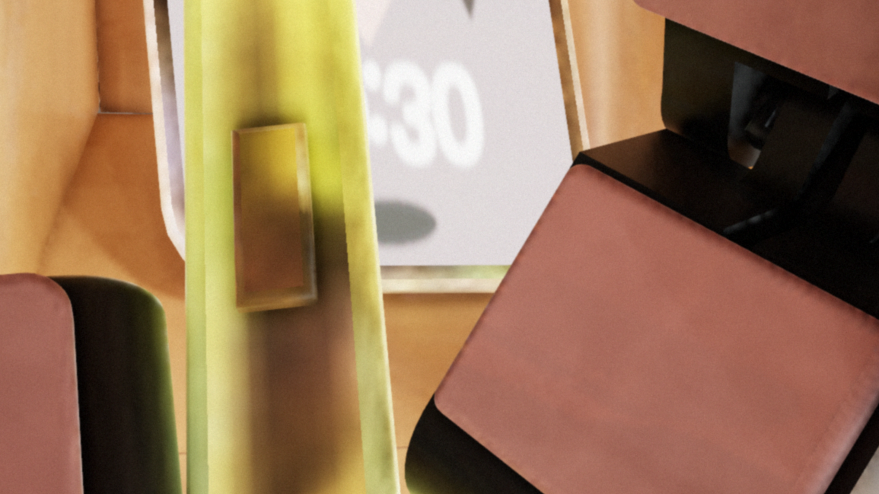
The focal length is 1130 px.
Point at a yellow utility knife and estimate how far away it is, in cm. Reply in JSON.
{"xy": [262, 74], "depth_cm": 9.5}
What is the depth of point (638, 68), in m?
0.197
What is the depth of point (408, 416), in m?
0.183
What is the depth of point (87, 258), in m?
0.222
